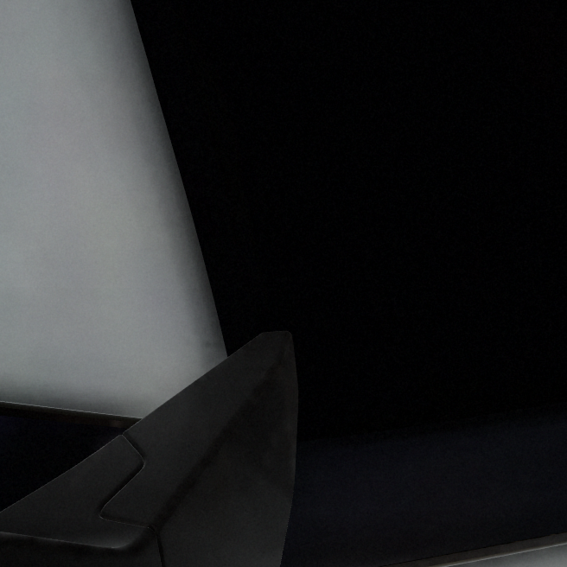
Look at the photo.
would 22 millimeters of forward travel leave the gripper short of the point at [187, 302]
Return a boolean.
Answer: true
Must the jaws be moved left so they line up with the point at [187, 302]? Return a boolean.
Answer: true
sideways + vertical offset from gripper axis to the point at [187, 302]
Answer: 49 millimeters to the left, 15 millimeters down
